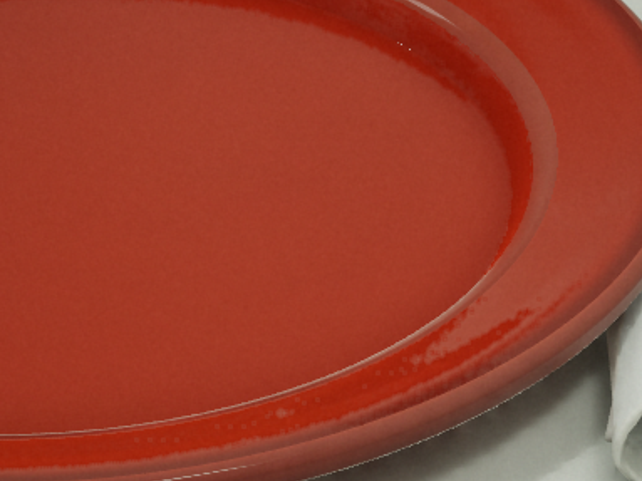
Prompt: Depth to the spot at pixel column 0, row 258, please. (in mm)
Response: 548 mm

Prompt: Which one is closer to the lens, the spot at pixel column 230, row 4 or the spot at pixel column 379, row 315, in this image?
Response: the spot at pixel column 379, row 315

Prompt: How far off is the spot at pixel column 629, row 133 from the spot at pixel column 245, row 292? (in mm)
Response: 84 mm

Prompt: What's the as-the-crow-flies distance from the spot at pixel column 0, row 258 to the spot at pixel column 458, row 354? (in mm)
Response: 102 mm

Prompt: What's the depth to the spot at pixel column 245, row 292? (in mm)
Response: 538 mm

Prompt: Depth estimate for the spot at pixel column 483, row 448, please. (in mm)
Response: 506 mm

